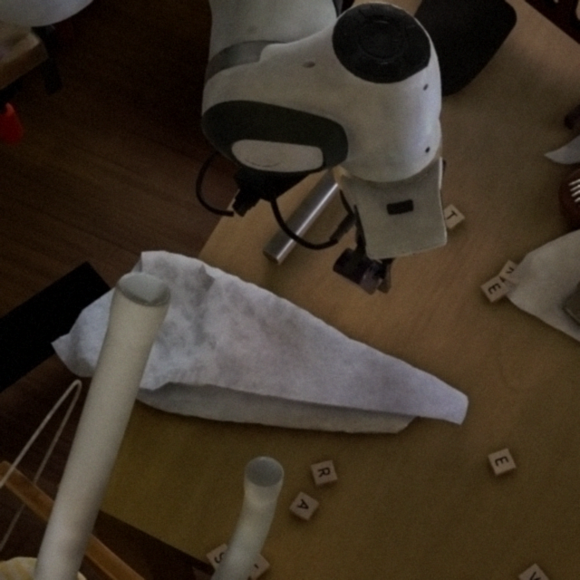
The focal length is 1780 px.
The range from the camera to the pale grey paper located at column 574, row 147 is 5.5 ft.
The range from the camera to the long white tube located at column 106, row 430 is 1.9 ft.
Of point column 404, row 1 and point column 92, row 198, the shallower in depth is point column 404, row 1.
